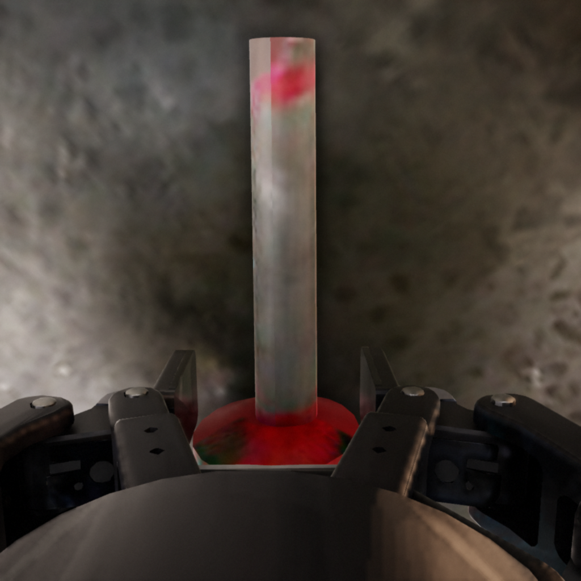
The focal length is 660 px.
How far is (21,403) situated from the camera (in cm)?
13.9

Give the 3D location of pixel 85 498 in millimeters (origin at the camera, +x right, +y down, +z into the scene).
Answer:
(-43, 44, 139)

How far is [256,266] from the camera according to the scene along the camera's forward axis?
20.6cm

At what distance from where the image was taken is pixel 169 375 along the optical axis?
165 mm

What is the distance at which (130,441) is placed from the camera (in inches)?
4.40

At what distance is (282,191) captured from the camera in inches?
7.68

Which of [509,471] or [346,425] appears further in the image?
[346,425]

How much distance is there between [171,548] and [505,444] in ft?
0.335

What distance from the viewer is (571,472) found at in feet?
0.373

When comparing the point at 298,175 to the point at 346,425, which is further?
the point at 346,425

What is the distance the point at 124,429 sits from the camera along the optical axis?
11.7 cm

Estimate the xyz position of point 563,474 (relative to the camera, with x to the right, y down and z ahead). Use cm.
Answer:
(4.8, 3.2, 11.6)

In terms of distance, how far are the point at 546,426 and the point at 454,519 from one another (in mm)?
74

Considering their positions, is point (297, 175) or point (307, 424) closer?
point (297, 175)

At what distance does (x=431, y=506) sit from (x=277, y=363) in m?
0.111

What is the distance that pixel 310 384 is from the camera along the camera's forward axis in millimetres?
216

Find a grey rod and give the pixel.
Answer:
(279, 270)

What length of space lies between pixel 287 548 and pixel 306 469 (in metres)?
0.069
